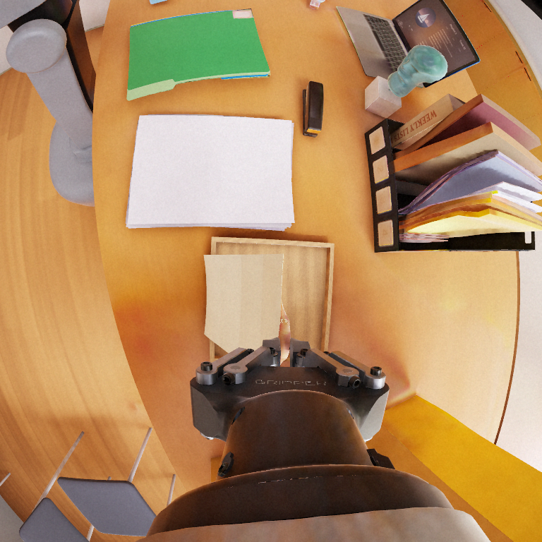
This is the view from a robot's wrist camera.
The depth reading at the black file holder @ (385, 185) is 479 mm.
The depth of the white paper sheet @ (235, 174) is 467 mm.
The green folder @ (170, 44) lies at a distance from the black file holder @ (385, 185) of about 572 mm.
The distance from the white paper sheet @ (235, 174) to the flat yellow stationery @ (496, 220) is 453 mm.
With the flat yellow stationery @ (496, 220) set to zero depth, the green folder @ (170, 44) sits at 118 mm.
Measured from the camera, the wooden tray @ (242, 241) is 464 mm away.
